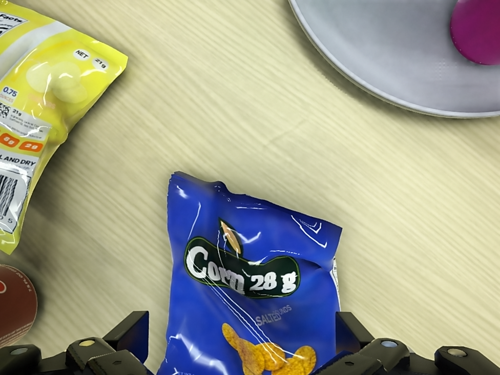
(1) Compute the distance along the gripper's forward axis from the finger tips to the point at (260,254).
Solution: 2.9 centimetres
(2) In the gripper frame, what is the left/right and up/down move toward the point at (121,252)?
Solution: left: 8.9 centimetres, up: 2.4 centimetres
(3) After going 4 centimetres forward, am I still short of the point at (121,252)? Return a boolean.
Solution: true
(4) Approach-axis distance from fingertips to the point at (16,213), please.
Solution: 3.8 centimetres
(5) Tell me the sideways offset of the point at (260,254) relative to the end effector.
Solution: right: 1.0 centimetres
